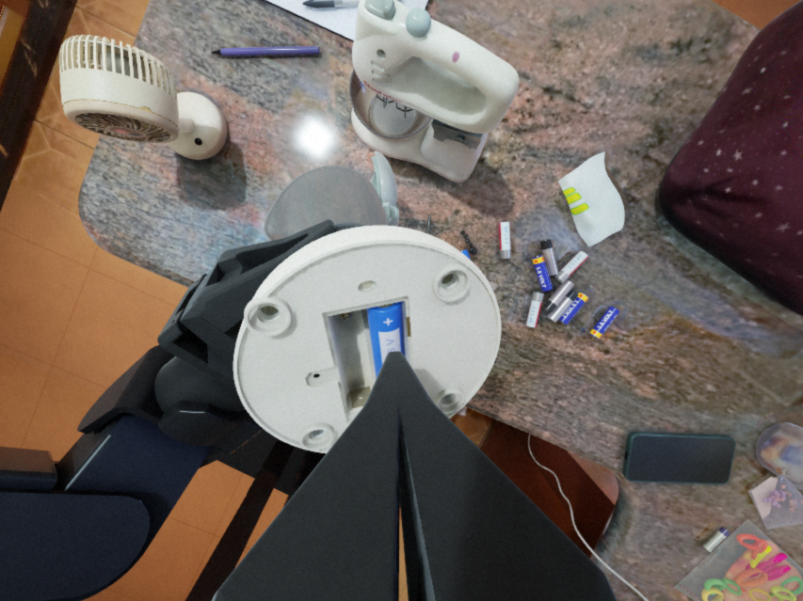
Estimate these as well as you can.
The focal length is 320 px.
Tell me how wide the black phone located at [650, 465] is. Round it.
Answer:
Around 8 cm.
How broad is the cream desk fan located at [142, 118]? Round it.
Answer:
Around 9 cm.
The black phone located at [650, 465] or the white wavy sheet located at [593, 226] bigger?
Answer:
The black phone.
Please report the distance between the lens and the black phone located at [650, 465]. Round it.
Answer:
Around 48 cm.
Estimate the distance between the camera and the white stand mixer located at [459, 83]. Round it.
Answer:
Around 28 cm.
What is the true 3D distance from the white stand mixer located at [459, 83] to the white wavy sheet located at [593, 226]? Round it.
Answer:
Around 29 cm.
